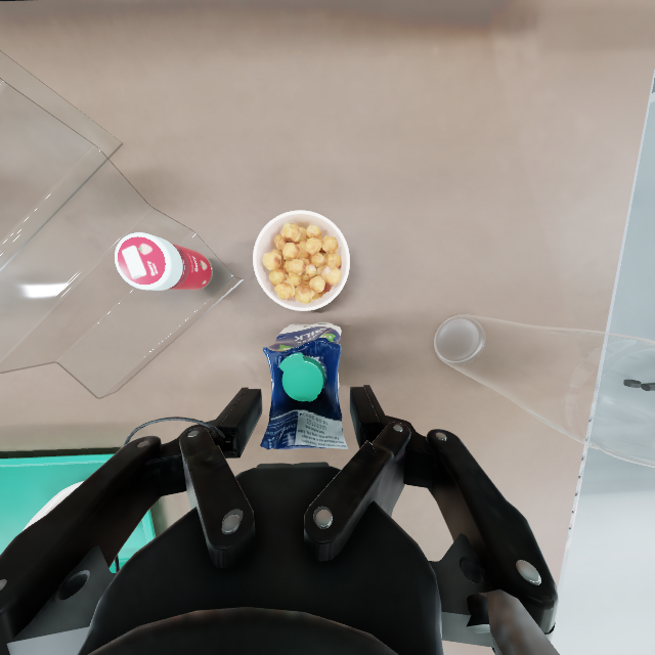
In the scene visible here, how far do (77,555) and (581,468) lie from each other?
0.67 m

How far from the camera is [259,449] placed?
0.37 metres

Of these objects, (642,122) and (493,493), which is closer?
(493,493)

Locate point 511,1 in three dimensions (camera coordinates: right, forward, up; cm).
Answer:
(23.1, 26.1, 40.9)

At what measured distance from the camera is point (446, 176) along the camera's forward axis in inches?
11.87

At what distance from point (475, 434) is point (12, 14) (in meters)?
0.87

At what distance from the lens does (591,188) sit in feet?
1.01

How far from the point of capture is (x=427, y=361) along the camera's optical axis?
13.66 inches

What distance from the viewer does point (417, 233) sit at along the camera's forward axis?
1.029 ft

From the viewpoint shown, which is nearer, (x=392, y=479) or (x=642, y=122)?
(x=392, y=479)

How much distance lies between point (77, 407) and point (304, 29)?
25.53 inches

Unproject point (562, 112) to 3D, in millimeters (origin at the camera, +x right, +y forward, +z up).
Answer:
(330, 292, 302)

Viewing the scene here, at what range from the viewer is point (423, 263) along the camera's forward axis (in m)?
0.32

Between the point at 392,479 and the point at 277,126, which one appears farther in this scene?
the point at 277,126

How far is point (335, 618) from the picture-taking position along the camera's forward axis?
4.5cm

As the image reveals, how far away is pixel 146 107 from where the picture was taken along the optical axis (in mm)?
279

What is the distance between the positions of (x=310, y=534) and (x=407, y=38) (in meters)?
0.49
